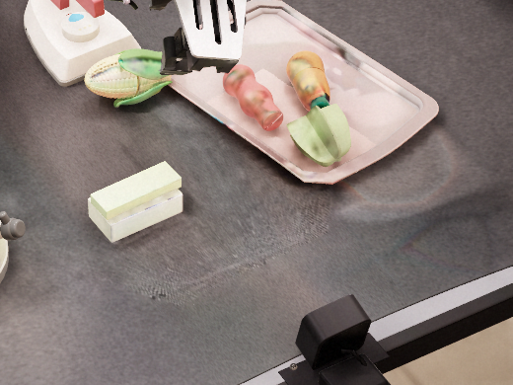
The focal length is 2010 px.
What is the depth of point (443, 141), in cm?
171.1
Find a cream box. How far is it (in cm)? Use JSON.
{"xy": [134, 220], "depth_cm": 161.4}
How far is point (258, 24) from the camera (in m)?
1.829
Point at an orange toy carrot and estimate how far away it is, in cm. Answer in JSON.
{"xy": [313, 94], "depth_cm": 171.7}
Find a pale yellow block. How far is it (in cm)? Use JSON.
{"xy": [127, 197], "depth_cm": 160.8}
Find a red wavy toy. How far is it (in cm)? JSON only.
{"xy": [251, 97], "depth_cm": 171.3}
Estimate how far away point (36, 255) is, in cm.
160.4
